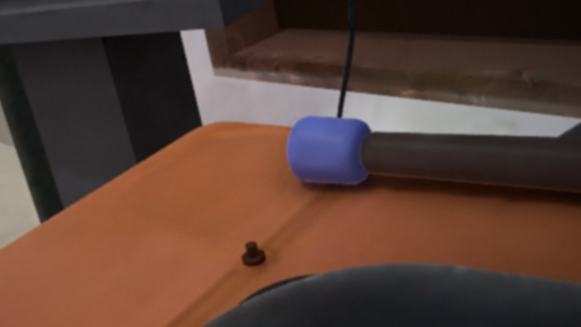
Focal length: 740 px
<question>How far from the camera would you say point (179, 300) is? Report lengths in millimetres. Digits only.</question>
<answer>116</answer>
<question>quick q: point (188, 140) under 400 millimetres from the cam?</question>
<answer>Yes</answer>
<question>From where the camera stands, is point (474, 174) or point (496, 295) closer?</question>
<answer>point (496, 295)</answer>
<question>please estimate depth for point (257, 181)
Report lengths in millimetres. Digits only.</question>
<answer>151</answer>
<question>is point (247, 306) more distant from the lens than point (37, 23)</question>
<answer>No</answer>
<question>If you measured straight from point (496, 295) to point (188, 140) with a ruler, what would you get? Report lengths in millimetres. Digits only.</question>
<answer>121</answer>
